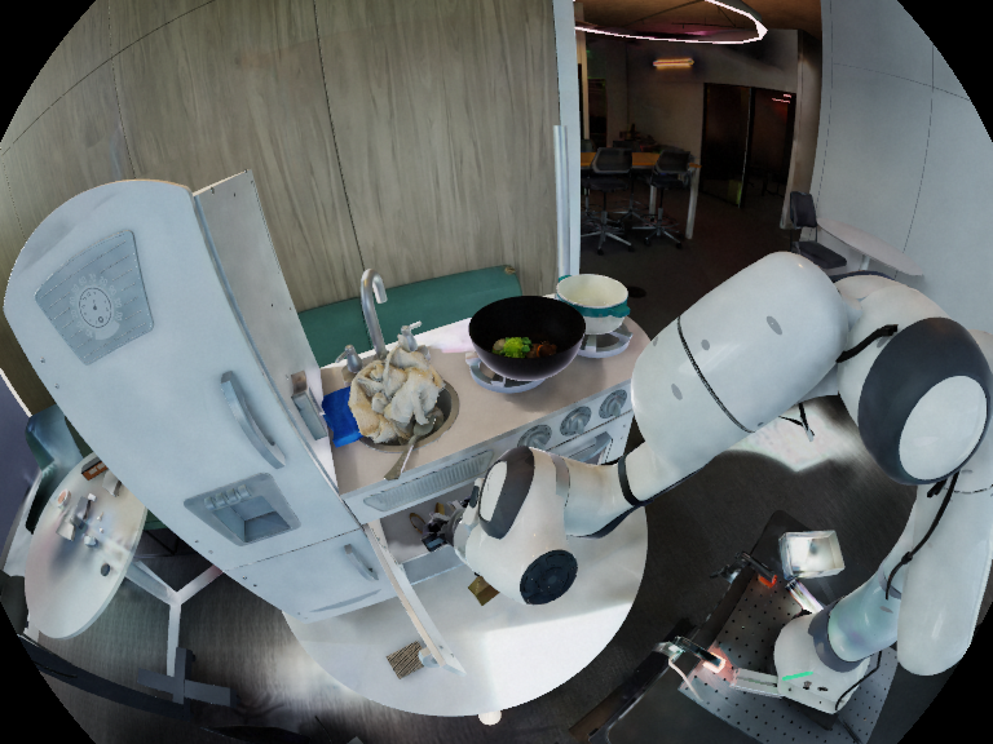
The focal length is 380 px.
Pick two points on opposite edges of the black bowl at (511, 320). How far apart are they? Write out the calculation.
True span ~ 16.5 cm
Opposite edges: (470, 338), (583, 338)
Apparent span = 583 - 470 = 113 px
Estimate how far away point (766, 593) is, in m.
0.497
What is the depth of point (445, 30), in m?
1.096
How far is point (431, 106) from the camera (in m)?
1.304
